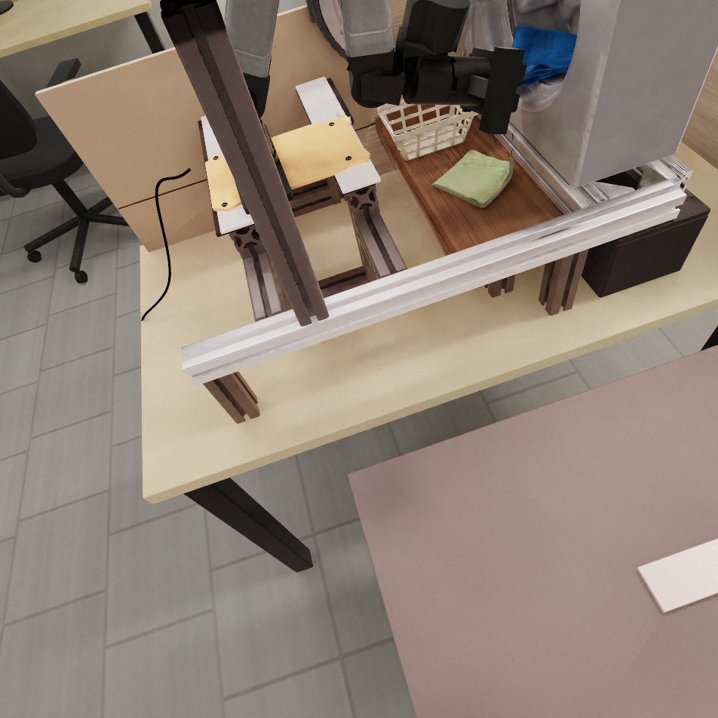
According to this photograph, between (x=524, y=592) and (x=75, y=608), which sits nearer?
(x=524, y=592)

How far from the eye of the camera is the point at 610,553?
565mm

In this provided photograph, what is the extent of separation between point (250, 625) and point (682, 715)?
3.459ft

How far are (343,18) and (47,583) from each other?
5.368ft

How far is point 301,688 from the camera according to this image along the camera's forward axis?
1.180 metres

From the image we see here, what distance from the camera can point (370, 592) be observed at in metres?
1.269

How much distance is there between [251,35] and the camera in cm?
54.5

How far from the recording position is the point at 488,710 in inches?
19.98

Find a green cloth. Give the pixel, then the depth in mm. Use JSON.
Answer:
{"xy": [469, 173], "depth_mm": 775}

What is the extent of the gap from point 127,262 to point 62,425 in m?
0.813

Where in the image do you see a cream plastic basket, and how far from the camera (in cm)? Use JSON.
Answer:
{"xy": [427, 145], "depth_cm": 84.4}

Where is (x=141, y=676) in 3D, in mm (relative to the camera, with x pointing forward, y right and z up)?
(1258, -555, -808)

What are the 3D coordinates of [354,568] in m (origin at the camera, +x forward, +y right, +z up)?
(1.309, -0.011, -0.558)

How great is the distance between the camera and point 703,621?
0.516 m

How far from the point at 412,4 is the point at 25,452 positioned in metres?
1.847

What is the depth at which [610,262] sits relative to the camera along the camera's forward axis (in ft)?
2.288

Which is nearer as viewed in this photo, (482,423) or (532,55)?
(532,55)

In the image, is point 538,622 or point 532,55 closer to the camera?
point 538,622

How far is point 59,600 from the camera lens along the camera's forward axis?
140.2 centimetres
